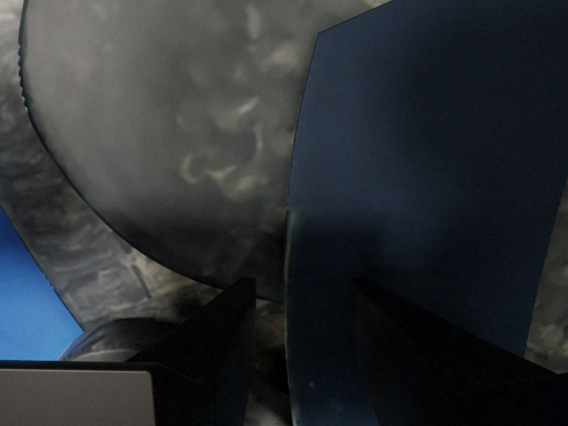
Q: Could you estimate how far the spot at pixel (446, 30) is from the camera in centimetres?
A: 10.4cm
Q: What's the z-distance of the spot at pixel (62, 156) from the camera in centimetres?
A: 10.7cm
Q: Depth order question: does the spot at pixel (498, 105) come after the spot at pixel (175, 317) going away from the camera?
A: No
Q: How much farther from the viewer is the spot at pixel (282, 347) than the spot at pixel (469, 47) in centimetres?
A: 4.5cm
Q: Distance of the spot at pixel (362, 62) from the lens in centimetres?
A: 10.4cm
